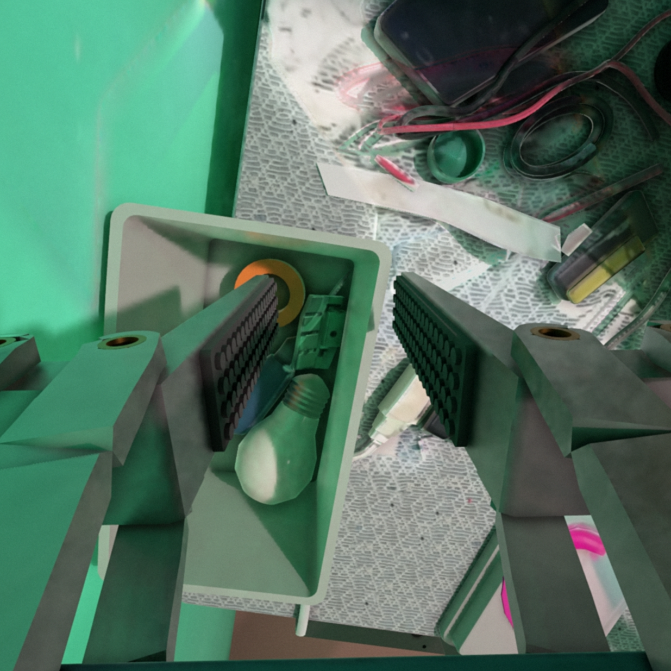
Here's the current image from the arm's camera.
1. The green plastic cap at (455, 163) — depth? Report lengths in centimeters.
22.2 centimeters
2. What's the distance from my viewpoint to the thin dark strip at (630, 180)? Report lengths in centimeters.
22.3 centimeters
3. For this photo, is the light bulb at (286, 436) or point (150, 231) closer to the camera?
Point (150, 231)
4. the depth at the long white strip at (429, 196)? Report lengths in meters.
0.224 meters
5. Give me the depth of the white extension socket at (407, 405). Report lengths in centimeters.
23.2 centimeters
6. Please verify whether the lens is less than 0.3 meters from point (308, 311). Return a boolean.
True
